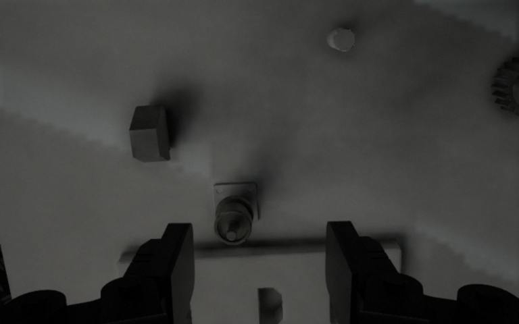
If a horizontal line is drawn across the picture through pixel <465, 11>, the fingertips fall below it.
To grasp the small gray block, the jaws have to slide left.
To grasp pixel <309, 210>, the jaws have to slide right.
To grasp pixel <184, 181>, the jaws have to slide left.
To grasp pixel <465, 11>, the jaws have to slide right.
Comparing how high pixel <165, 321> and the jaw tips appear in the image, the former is lower.
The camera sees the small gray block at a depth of 172 millimetres.
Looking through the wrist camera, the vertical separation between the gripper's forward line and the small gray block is 34 millimetres up.
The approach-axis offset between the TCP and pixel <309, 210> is 56 millimetres.
